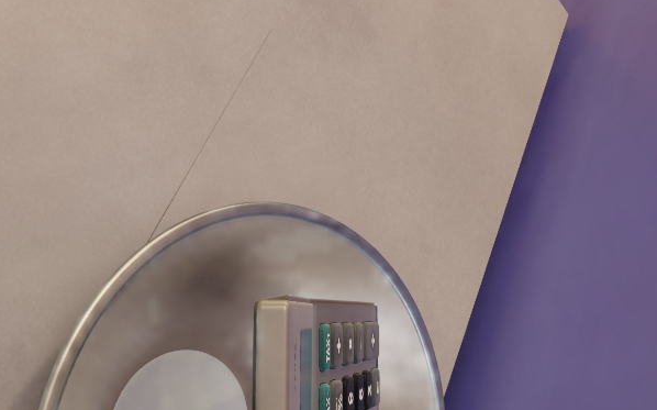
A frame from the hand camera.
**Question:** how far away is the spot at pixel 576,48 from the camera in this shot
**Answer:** 605 millimetres

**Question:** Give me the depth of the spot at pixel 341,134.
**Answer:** 431 millimetres

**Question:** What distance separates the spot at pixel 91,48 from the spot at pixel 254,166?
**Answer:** 101 millimetres

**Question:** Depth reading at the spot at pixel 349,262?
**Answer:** 333 millimetres

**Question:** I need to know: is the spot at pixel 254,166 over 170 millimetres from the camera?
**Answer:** Yes

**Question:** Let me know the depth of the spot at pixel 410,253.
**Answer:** 459 millimetres

